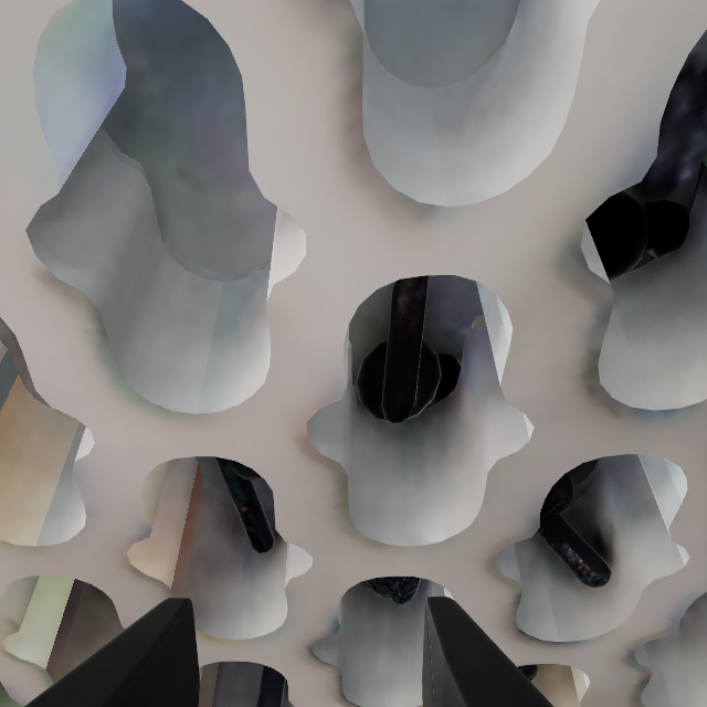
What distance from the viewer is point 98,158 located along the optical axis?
108 millimetres

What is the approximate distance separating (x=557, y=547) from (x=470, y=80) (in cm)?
10.0

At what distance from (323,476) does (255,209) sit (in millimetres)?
48

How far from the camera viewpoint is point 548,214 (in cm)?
8.3

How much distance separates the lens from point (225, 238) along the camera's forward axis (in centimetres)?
12.8

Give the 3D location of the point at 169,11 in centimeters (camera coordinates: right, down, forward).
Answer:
(-2.7, -5.0, 10.4)

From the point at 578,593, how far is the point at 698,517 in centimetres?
4.2

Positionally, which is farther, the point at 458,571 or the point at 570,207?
the point at 458,571

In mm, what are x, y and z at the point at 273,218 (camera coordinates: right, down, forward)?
(-14, -24, 125)

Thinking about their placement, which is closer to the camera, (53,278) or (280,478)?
(53,278)

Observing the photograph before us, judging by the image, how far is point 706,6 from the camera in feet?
0.224

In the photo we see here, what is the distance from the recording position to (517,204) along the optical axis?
0.270ft

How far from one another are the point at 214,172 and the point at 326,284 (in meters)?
0.042

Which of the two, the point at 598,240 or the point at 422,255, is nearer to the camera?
the point at 422,255

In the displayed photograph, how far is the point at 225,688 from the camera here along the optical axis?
0.200 meters

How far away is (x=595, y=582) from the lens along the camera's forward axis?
0.477 feet

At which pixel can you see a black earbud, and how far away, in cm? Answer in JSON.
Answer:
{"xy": [400, 372], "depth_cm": 13.2}

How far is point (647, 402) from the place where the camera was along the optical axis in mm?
104
